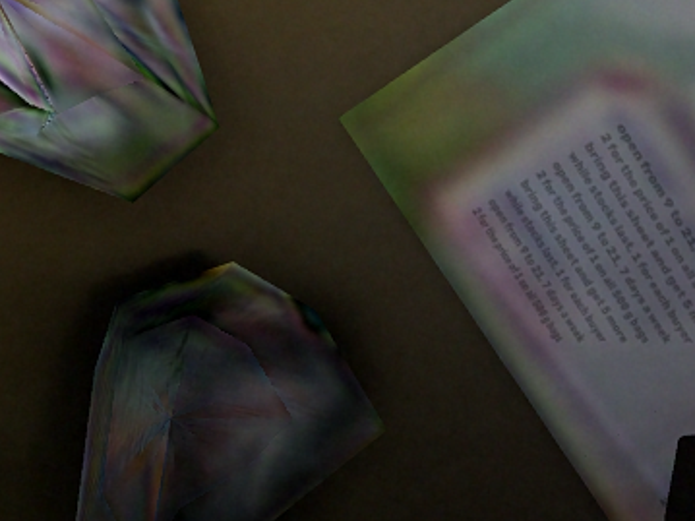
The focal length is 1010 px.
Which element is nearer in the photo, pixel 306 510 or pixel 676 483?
pixel 676 483

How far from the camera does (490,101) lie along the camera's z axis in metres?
0.161

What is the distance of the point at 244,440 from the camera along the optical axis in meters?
0.161

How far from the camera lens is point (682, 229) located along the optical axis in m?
0.165

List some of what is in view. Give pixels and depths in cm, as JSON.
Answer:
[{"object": "crumpled paper", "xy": [208, 405], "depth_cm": 15.5}]

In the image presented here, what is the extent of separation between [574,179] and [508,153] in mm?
12

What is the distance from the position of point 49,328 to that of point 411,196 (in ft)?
0.208

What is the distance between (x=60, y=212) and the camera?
163mm

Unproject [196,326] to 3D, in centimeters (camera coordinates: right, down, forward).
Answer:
(-2.3, 1.0, 15.6)

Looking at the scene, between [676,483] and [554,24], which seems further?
[554,24]

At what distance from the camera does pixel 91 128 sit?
0.151 meters

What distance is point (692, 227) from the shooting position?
165mm

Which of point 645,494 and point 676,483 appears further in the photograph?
point 645,494

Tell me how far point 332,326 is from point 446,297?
0.064 feet

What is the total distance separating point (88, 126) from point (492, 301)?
0.070 meters

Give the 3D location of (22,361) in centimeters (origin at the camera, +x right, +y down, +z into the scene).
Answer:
(-5.4, 1.7, 16.8)

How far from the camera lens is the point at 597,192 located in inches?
6.45

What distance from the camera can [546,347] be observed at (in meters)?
0.169
